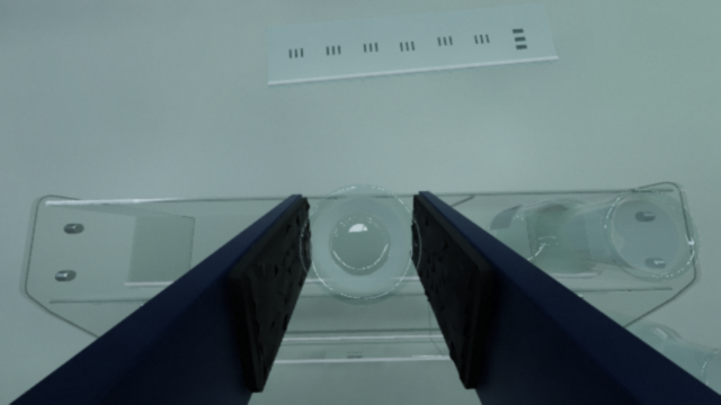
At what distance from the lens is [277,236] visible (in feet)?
0.18

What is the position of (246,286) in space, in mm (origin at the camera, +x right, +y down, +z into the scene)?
(-19, 14, 41)

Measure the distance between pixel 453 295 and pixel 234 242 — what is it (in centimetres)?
4.5

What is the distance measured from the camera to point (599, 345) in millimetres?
23

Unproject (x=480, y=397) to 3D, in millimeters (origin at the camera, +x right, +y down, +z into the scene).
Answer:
(21, 35, 44)

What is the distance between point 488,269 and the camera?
0.127 ft

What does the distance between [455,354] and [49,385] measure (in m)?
0.06

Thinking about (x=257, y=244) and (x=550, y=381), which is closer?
(x=550, y=381)

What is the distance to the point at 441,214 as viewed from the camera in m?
0.06

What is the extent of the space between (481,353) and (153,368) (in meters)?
0.05

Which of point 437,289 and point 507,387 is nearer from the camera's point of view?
point 507,387

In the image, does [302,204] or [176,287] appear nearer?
[176,287]

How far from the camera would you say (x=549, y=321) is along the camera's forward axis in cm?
2.7

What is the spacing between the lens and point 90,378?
21 millimetres

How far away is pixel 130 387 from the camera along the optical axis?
2.2 centimetres

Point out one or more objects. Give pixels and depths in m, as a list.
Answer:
- clear reagent bottle [379, 260]: 0.150 m

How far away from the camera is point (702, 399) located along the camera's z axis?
0.02 metres
